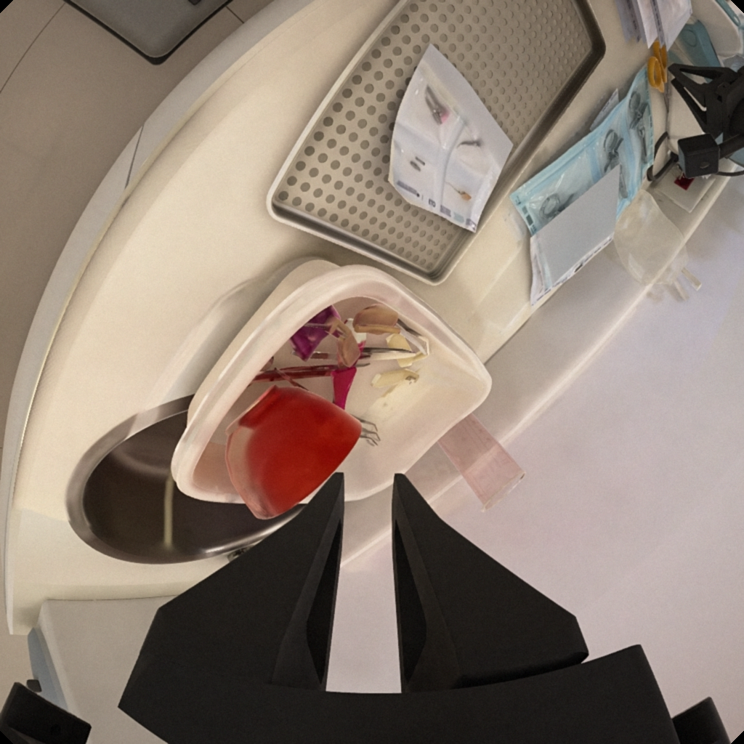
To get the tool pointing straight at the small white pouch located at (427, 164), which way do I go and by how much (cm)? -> right 3.6 cm, up 12.0 cm
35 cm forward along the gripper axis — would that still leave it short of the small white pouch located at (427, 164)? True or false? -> false
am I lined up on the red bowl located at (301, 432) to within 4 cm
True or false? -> false
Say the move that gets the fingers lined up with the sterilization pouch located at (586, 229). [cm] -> right 26.3 cm, up 9.5 cm
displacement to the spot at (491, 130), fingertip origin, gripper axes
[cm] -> right 9.0 cm, up 15.8 cm, forward 18.4 cm
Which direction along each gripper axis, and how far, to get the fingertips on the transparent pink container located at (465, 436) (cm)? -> right 11.1 cm, down 15.8 cm, forward 26.1 cm
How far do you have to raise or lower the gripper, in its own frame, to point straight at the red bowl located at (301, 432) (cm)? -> down 5.2 cm
